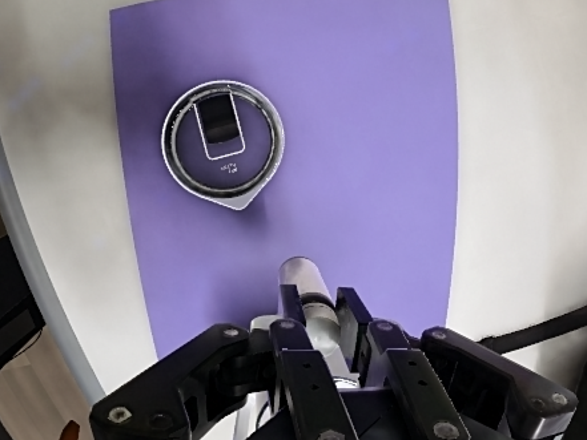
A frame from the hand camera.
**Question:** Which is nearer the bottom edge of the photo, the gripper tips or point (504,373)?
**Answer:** point (504,373)

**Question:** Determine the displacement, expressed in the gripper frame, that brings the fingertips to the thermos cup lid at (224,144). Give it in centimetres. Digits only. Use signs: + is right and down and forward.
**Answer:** -4.7, -6.8, 12.7

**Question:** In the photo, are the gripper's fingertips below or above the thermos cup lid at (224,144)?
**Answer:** below

